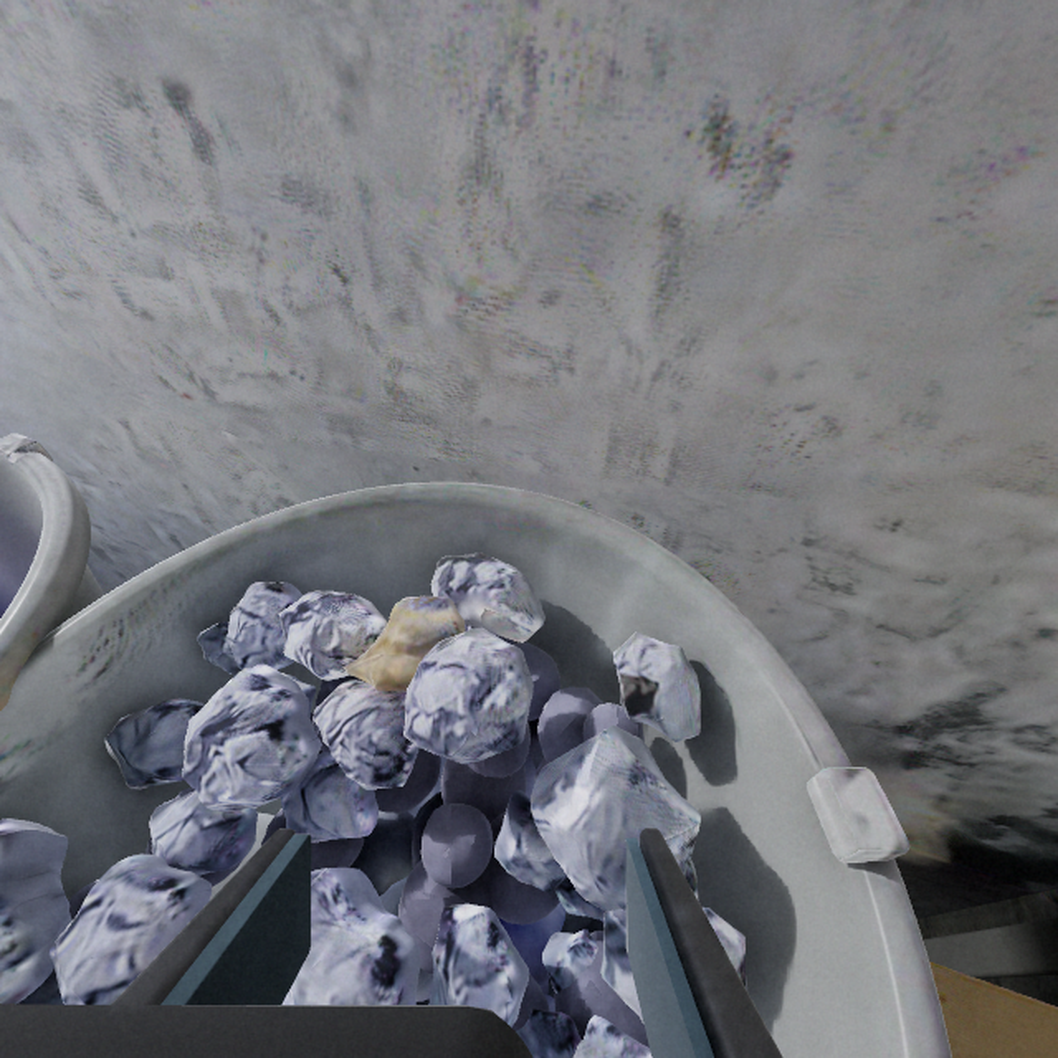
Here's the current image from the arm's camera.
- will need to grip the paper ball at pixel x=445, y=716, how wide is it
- 4.0 centimetres
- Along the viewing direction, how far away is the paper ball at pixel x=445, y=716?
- 14.2 centimetres
